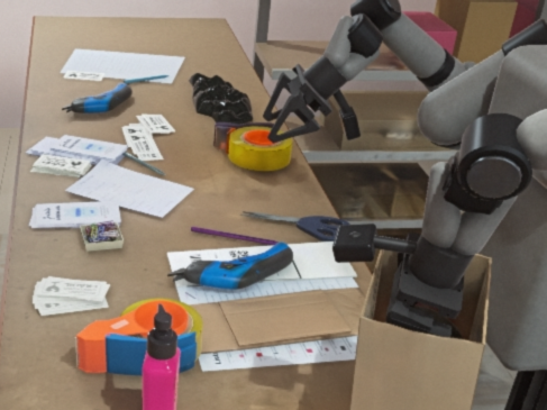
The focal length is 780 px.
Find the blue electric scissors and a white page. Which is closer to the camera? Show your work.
Blue electric scissors: pixel (106, 103), depth ≈ 181.1 cm
White page: pixel (162, 64), depth ≈ 214.2 cm
Comparison: 181.1 < 214.2
Closer to the camera: blue electric scissors
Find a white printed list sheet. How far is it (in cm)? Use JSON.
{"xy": [308, 352], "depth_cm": 110.2}
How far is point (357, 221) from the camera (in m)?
2.590
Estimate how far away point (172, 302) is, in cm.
109.1
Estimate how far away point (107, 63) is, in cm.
213.1
